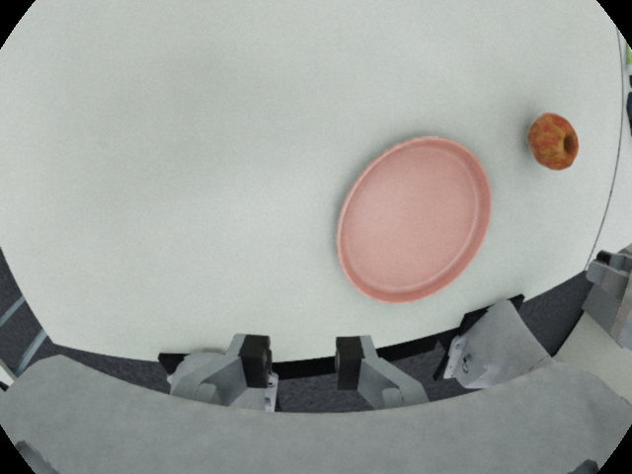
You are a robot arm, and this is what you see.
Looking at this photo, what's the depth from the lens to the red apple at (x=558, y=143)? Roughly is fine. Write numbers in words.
eighteen centimetres
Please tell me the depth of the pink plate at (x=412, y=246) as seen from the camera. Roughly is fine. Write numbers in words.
twenty-eight centimetres
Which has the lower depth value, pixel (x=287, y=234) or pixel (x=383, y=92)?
pixel (x=383, y=92)
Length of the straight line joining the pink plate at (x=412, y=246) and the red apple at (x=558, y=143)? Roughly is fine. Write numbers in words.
twenty-three centimetres
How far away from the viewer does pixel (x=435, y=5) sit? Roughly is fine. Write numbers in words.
sixteen centimetres
